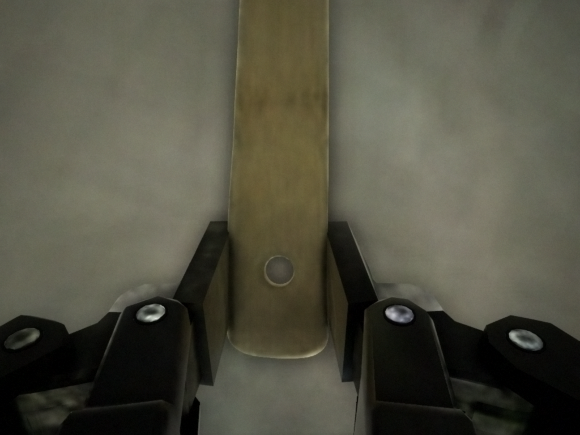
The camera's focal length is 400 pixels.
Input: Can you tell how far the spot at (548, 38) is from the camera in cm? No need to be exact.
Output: 14
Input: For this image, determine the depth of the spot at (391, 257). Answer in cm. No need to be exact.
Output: 13
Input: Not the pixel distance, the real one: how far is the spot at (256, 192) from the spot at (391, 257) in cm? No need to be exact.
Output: 6
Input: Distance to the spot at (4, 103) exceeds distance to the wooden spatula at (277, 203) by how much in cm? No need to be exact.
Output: 3
